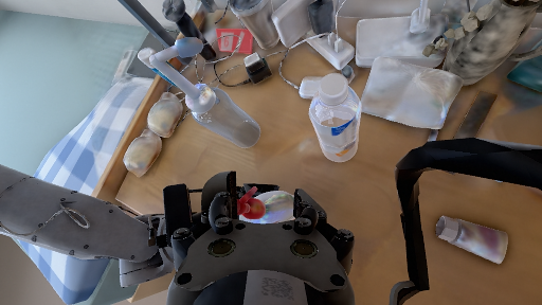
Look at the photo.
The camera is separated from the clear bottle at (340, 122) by 24.2 cm.
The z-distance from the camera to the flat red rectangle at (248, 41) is 53.6 cm.
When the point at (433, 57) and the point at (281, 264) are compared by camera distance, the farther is the point at (433, 57).
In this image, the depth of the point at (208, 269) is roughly 9.1 cm.
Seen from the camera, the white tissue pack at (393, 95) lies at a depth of 34.8 cm.
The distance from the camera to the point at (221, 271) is 9.0 cm.
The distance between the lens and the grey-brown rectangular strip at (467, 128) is 34.7 cm.
